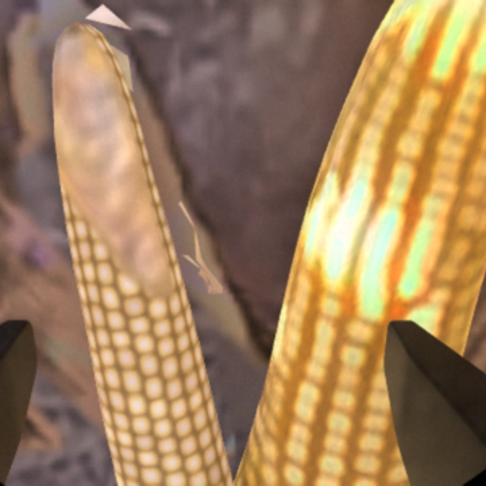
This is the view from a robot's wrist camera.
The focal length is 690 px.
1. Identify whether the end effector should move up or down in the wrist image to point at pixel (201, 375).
Down in the wrist-cam view.
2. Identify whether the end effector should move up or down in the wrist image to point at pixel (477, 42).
Up in the wrist-cam view.
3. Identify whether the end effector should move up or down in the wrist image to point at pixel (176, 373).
Down in the wrist-cam view.
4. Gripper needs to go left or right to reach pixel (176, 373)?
My answer: left.
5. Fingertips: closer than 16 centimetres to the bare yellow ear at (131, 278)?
yes
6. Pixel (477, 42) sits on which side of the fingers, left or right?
Right for pixel (477, 42).
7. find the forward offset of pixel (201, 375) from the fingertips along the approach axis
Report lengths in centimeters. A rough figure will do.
7 centimetres or so.
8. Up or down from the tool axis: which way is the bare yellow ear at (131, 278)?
The gripper should go down.
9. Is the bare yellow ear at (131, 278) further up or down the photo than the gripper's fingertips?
In the photo, the bare yellow ear at (131, 278) appears further up.
